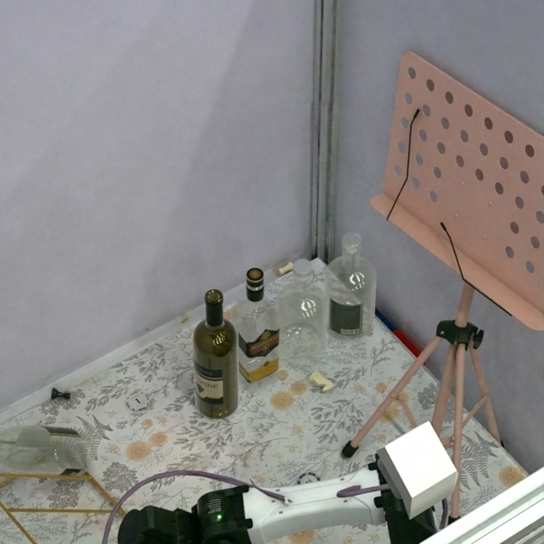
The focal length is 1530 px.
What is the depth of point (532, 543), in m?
2.452
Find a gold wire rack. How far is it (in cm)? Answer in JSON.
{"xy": [92, 511], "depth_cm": 241.7}
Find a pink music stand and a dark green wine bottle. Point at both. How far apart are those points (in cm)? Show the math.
Pink music stand: pixel (474, 235), depth ≈ 228.3 cm
Dark green wine bottle: pixel (223, 383), depth ≈ 253.8 cm
Difference across the image ≈ 45.3 cm
Depth difference = 253.8 - 228.3 = 25.5 cm
Total distance = √(difference across the image² + depth difference²) = √(45.3² + 25.5²) = 52.0 cm
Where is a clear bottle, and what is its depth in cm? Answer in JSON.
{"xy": [296, 321], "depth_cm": 257.9}
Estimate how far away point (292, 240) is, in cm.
283.9
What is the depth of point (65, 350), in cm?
264.8
